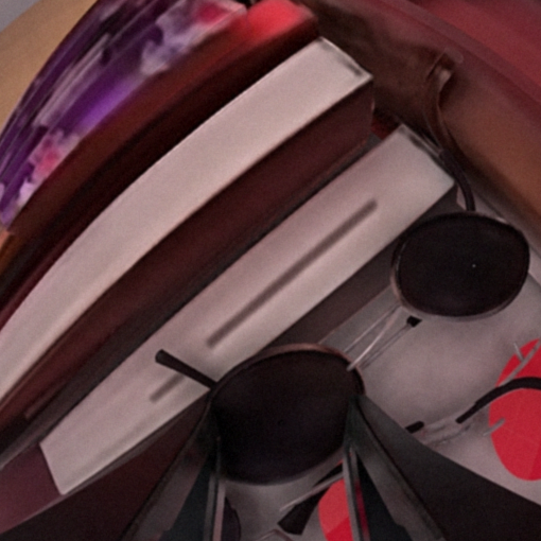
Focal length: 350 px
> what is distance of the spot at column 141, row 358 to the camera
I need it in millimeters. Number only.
113
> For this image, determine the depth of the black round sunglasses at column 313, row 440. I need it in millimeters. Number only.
88
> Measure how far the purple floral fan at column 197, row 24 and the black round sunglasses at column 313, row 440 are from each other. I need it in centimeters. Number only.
12.1
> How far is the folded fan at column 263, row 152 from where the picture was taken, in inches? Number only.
3.5
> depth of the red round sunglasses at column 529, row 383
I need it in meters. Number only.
0.094
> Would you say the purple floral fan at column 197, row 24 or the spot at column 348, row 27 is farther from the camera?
spot at column 348, row 27
